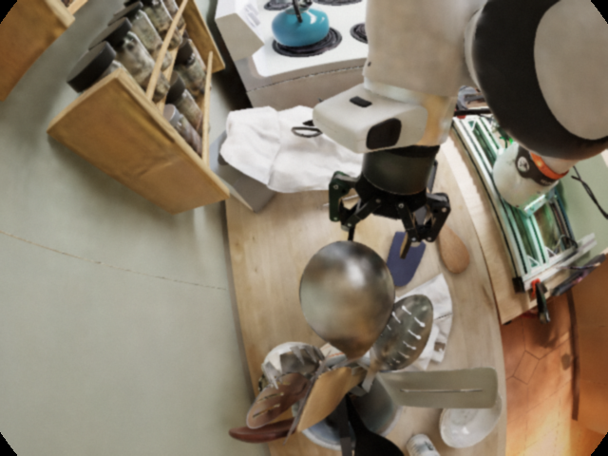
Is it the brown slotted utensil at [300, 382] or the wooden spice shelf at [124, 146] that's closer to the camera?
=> The wooden spice shelf
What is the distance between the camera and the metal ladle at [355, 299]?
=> About 19.4 cm
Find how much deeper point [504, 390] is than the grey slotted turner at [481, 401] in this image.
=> About 18.1 cm
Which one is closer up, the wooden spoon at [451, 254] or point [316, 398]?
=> Point [316, 398]
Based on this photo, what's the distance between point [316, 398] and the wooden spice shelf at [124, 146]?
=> About 28.2 cm
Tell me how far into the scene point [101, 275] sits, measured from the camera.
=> About 18.6 cm
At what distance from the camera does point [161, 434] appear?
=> About 17.9 cm
